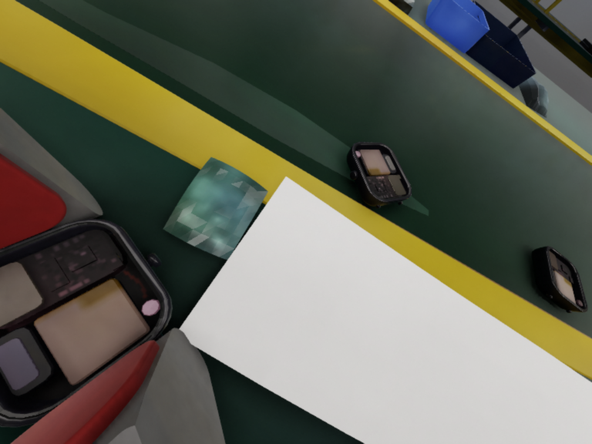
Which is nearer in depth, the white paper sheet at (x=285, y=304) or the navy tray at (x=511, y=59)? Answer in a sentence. The nearer one is the white paper sheet.
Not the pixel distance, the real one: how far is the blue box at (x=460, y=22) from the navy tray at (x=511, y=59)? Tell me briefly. Around 11.1cm.
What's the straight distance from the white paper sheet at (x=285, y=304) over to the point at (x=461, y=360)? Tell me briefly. Around 9.7cm.
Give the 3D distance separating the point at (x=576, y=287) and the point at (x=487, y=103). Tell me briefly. 26.3cm
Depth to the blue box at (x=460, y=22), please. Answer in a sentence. I'd estimate 28.9cm.
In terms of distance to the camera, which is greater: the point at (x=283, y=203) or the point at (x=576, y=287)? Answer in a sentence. The more distant is the point at (x=576, y=287).
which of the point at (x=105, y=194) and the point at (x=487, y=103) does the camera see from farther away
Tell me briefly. The point at (x=487, y=103), by depth.
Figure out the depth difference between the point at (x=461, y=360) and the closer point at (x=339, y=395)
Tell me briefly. Estimated 2.6cm.
